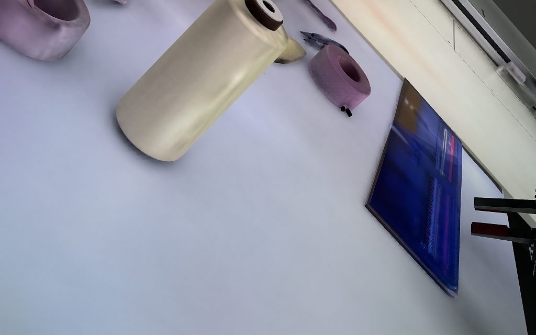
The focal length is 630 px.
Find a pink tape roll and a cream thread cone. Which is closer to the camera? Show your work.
Pink tape roll: pixel (341, 78), depth ≈ 73.9 cm
Cream thread cone: pixel (182, 89), depth ≈ 39.4 cm
Comparison: 39.4 < 73.9
Closer: cream thread cone
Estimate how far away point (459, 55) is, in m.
1.675
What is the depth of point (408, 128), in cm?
90.6
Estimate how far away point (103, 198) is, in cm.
37.7
